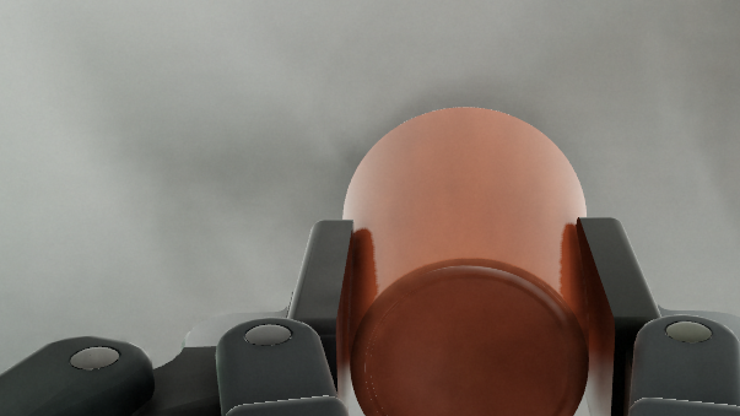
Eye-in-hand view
Please estimate how far the orange cup located at [470, 190] lies from the surface at [583, 358]. In m, please. 0.029 m
how far away is the orange cup located at [470, 190] from the camera in this shot
In m, please. 0.169 m
whats closer to the camera the surface at [200, 388] or the surface at [630, 139] the surface at [200, 388]
Is the surface at [237, 71] nearer than 0.41 m to the camera or not? Yes or no? yes
